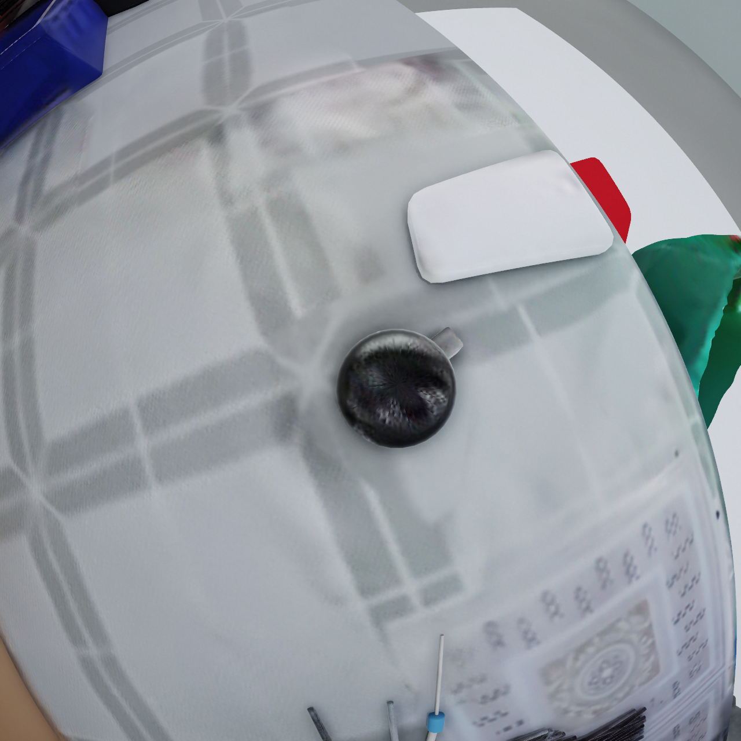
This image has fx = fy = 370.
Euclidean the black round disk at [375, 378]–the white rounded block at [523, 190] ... 16.3 centimetres
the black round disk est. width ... 6.1 centimetres
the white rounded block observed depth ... 21.3 centimetres
